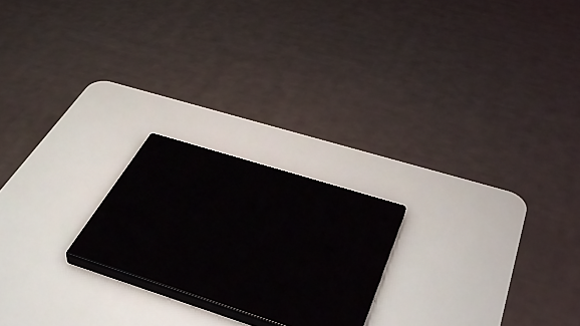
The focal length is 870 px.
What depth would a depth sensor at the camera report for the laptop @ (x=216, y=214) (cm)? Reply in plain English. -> It's 114.8 cm away.
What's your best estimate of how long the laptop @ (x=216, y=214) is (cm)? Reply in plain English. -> Around 37.8 cm, longest side.
